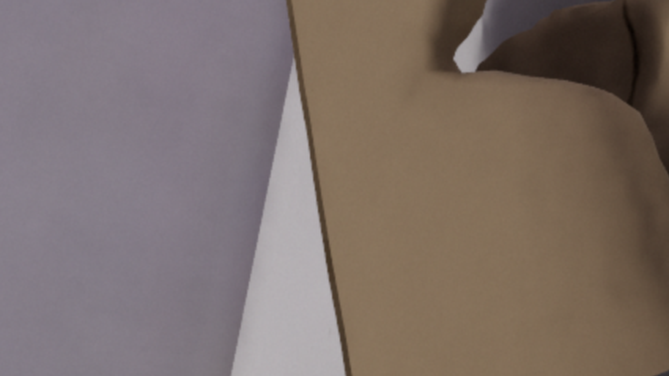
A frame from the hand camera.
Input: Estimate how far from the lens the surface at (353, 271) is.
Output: 26.4 cm
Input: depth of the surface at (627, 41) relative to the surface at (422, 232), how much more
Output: 4.2 cm
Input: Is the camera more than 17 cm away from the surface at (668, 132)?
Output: Yes
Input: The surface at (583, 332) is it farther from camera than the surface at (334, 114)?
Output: No
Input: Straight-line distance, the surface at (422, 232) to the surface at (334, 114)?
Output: 5.6 cm
